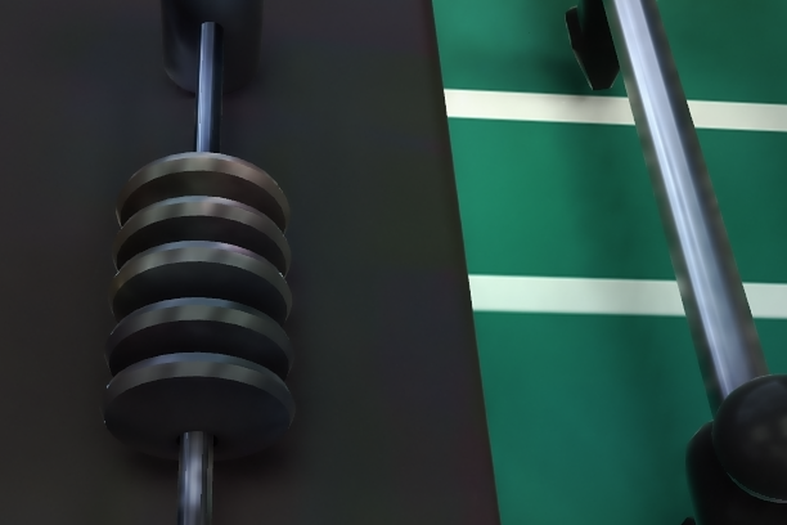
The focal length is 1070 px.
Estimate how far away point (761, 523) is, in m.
0.239
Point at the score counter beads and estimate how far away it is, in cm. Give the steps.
Pixel: (241, 402)
Edge pixels: (113, 378), (285, 378)
Size in the image = 285 - 113 = 172 px
True size ≈ 2.8 cm
Distance from the camera = focal length * true size / size in the image = 1070 * 2.8 / 172 = 17.4 cm
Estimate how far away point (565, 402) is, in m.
0.349
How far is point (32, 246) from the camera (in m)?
0.225
